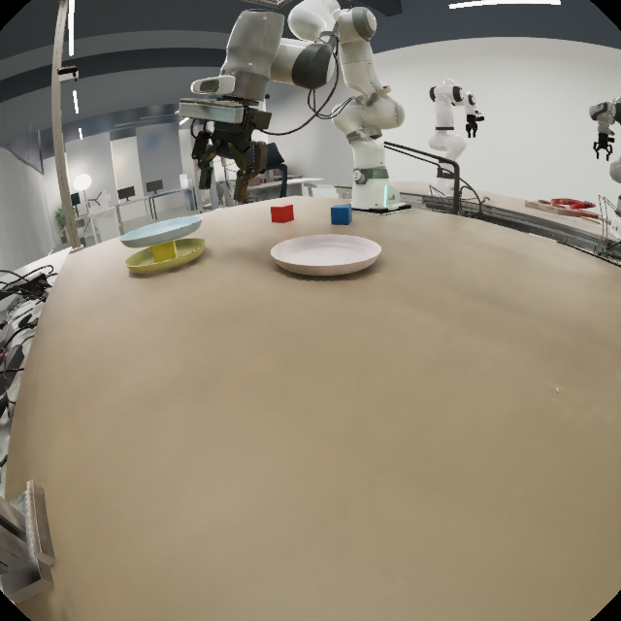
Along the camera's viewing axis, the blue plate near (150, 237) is 45.2 cm out.
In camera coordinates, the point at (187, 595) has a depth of 8.2 cm.
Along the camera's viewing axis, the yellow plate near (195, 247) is 61.4 cm out.
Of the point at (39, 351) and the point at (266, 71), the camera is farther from the point at (266, 71).
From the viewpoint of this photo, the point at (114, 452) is 15.8 cm away.
